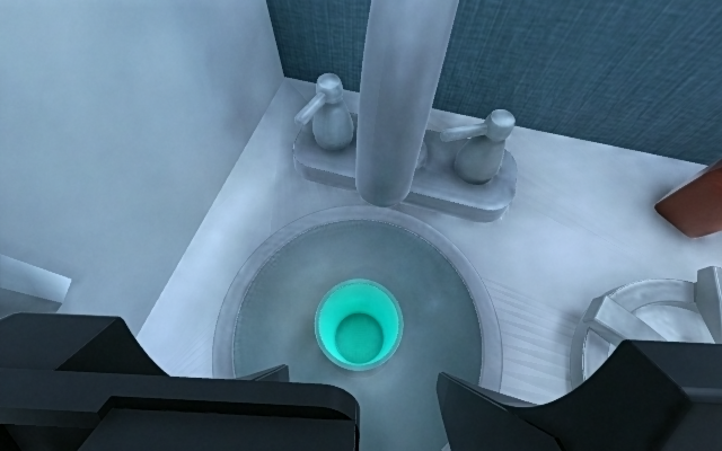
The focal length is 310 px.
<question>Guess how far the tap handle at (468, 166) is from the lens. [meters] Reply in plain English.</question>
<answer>The estimated depth of the tap handle at (468, 166) from the camera is 0.190 m.</answer>
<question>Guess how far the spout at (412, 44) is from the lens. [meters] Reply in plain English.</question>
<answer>The estimated depth of the spout at (412, 44) from the camera is 0.062 m.</answer>
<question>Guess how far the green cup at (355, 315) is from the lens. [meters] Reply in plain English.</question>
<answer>The estimated depth of the green cup at (355, 315) from the camera is 0.233 m.</answer>
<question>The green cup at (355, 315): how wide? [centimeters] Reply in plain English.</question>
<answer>The span of the green cup at (355, 315) from edge to edge is 4.8 cm.</answer>
